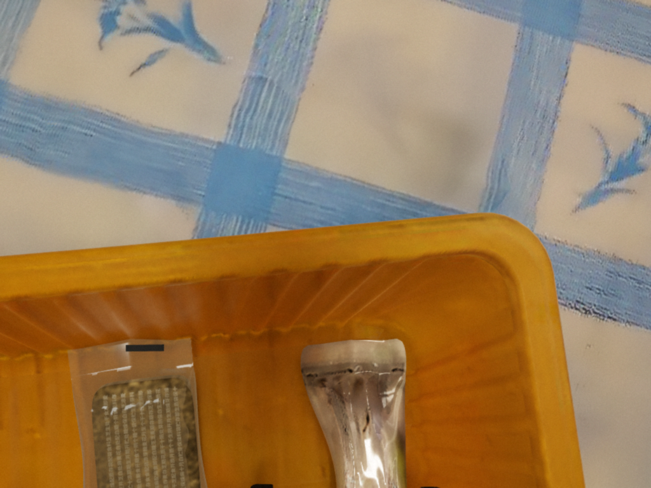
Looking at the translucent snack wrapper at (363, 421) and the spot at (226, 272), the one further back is the translucent snack wrapper at (363, 421).
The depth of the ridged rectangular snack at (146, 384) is 20.9 cm.
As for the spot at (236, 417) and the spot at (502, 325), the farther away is the spot at (236, 417).
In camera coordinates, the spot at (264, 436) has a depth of 22.9 cm.
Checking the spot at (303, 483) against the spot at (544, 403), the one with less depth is the spot at (544, 403).
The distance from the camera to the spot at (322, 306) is 21.8 cm.
